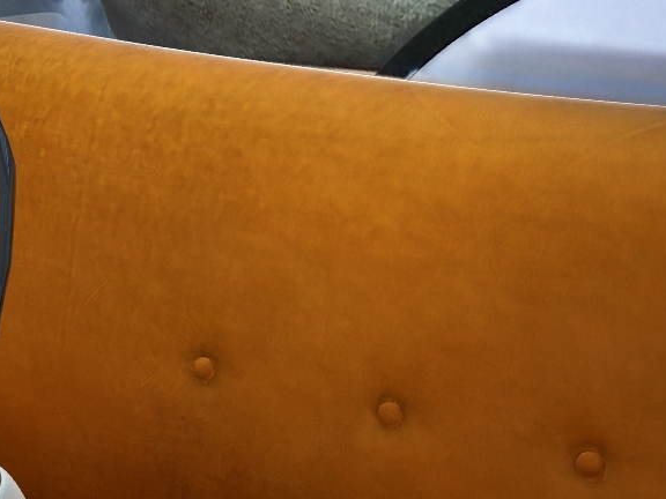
Question: Between pixel (621, 396) and pixel (38, 439), what's closest to the camera?
A. pixel (38, 439)
B. pixel (621, 396)
Answer: B

Question: Estimate depth: pixel (627, 241).
A. 13 in
B. 20 in
C. 30 in
D. 9 in
Answer: C

Question: Need to know if pixel (533, 307) is further from the camera than pixel (442, 77).
A. No
B. Yes
Answer: A

Question: Let me know the depth of pixel (312, 179).
A. 60 in
B. 106 in
C. 34 in
D. 187 in
Answer: C

Question: How far is pixel (510, 118) from where the picture was taken?
A. 66 in
B. 32 in
Answer: B

Question: Distance between pixel (442, 77) and pixel (312, 179) please
A. 7 in
B. 4 in
Answer: A

